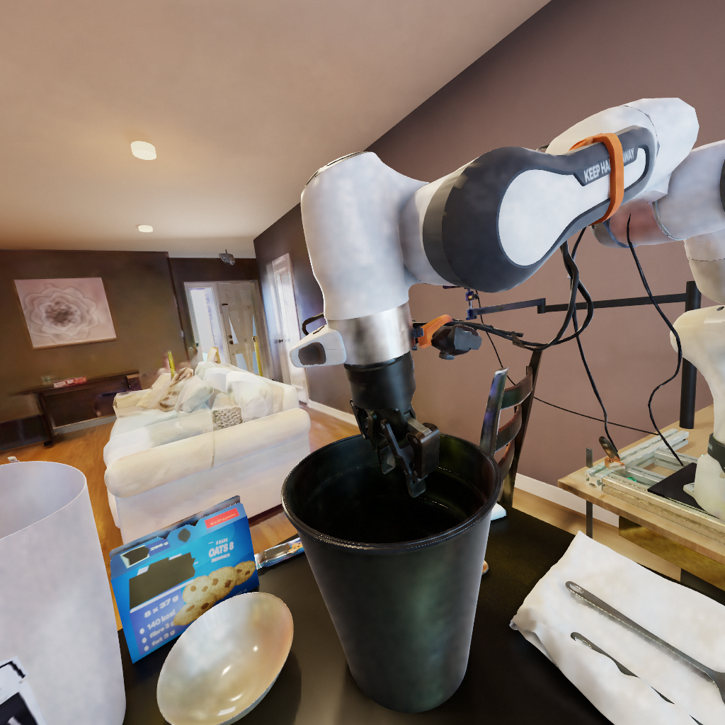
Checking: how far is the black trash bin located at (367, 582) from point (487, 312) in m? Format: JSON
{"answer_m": 1.003}

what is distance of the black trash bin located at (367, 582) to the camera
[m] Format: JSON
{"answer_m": 0.303}

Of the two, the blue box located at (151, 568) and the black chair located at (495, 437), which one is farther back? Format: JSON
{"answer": "black chair"}

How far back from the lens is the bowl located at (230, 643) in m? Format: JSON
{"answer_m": 0.465}

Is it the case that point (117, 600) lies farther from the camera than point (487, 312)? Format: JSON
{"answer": false}

